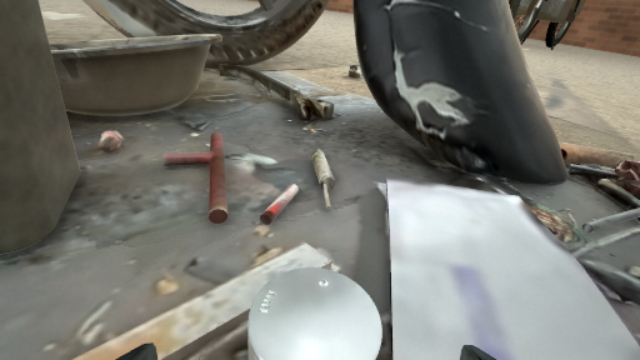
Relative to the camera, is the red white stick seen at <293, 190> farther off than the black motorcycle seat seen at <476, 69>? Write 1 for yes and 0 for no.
0

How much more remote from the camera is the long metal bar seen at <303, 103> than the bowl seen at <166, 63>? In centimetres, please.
9.0

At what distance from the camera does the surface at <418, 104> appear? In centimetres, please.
33.3

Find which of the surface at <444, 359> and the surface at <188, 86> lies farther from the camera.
surface at <188, 86>

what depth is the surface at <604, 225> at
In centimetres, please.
25.9

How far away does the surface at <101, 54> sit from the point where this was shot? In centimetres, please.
30.9

